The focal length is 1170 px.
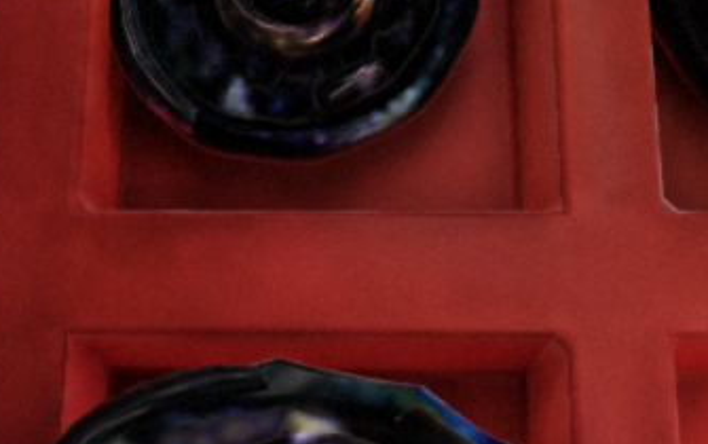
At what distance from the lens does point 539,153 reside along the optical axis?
0.15m

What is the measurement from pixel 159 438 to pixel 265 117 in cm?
5.2

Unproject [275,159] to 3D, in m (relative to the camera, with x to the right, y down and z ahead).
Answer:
(-0.011, -0.008, 0.158)

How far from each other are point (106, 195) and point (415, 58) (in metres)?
0.05

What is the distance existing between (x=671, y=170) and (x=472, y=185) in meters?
0.03

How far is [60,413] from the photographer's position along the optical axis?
5.41 inches

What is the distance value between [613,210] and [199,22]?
0.198ft

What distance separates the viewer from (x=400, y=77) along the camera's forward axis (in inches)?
6.23

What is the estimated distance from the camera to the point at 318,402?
12.6 cm

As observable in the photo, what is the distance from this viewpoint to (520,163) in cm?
16.2

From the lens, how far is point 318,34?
15.3cm

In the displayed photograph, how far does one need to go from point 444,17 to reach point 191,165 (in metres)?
0.04

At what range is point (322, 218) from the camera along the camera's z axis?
0.14 meters

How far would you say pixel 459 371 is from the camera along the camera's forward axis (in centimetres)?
15.7

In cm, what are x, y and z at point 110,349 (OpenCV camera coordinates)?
(-3.1, 1.6, 14.7)

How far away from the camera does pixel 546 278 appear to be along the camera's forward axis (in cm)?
14.1

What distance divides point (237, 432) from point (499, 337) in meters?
0.04

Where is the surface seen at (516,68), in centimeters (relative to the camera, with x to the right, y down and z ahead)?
(2.3, -2.2, 16.6)
